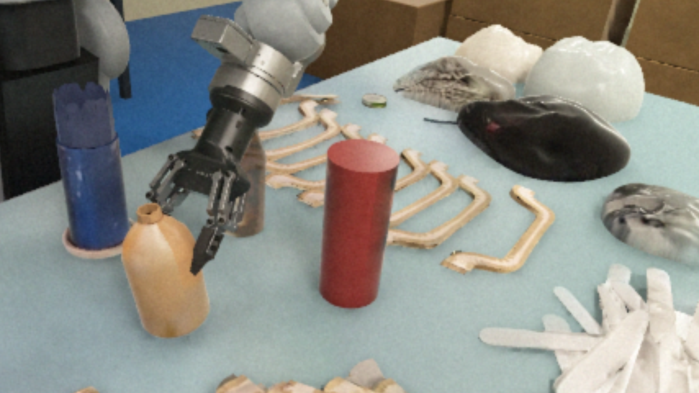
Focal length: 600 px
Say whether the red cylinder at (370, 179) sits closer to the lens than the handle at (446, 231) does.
yes
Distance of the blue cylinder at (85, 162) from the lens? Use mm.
679
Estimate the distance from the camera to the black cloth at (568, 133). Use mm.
1070
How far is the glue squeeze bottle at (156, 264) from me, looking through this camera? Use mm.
560
